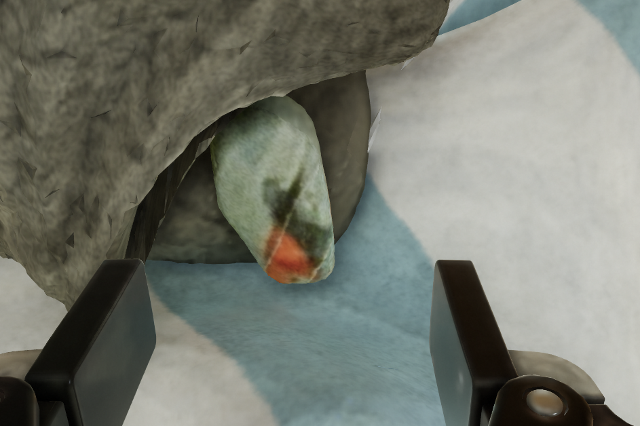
1. Determine how far the end effector tips are from the small green cloth at (277, 175).
Around 2.4 inches to the small green cloth at (277, 175).
2. Lateral shift needed to align the end effector with the surface at (573, 198)?
Probably 3.0 inches to the right.
3. how far to the surface at (522, 70) from gripper tips in each direction
Move 2.6 inches to the right, 1.1 inches up and 3.2 inches forward.
4. Looking down the gripper's axis, how far ahead of the tips is the surface at (573, 198)?
That'd be 1.9 inches.
